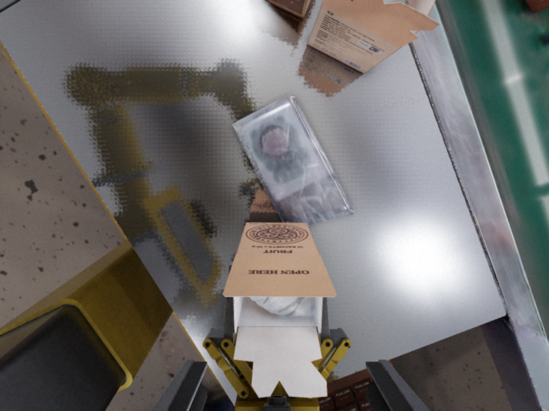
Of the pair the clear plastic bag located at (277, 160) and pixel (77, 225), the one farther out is pixel (77, 225).
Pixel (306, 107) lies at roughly 0.350 m from the camera.
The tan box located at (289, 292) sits 0.192 m from the camera.
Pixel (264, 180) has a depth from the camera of 0.364 m.
